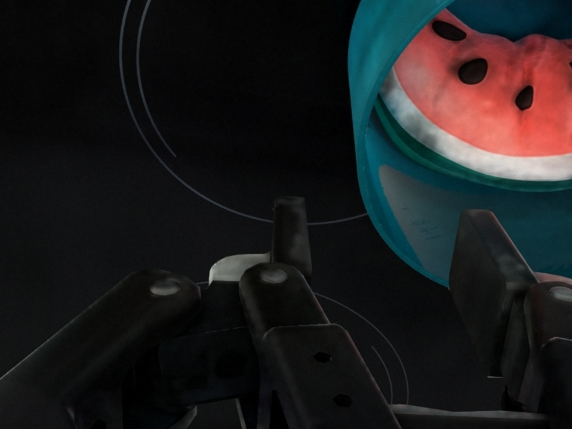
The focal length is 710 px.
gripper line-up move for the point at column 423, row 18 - right 0 inches, up 2 inches
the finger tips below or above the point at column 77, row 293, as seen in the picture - above
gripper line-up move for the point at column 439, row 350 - right 2 inches, down 5 inches
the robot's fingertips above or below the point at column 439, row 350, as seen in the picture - above
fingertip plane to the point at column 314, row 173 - 5 inches
